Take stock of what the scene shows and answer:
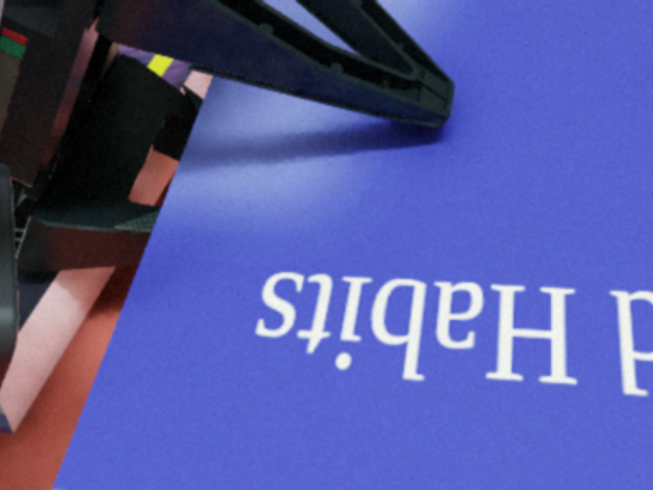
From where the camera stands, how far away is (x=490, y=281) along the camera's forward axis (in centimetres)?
20.1

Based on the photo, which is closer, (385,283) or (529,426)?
(529,426)

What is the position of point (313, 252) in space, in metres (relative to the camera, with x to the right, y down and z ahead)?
(-0.003, 0.002, 0.211)

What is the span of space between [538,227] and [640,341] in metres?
0.035

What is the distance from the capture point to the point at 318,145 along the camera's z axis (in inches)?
9.27

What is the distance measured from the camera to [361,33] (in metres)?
0.231

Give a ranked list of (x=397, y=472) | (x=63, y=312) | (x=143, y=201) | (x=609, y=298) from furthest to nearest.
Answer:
(x=143, y=201) > (x=63, y=312) > (x=609, y=298) > (x=397, y=472)

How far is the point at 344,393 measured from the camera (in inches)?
7.26

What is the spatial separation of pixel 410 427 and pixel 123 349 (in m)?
0.058

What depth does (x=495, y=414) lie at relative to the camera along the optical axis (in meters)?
0.179

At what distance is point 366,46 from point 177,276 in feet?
0.227

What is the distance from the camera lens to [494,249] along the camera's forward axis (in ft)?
0.680

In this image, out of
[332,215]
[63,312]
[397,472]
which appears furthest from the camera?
[63,312]

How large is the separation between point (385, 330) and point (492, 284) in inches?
0.95

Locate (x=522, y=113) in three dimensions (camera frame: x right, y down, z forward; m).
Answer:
(0.046, -0.031, 0.238)

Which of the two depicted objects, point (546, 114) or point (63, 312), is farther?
point (63, 312)

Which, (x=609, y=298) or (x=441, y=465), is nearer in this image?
(x=441, y=465)

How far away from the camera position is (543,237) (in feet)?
0.684

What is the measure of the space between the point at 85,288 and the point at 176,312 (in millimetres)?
74

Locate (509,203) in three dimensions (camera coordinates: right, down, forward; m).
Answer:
(0.039, -0.009, 0.217)

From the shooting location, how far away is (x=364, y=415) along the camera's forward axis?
18.1cm

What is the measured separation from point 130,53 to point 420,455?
19.4 cm

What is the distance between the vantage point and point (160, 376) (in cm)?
19.1
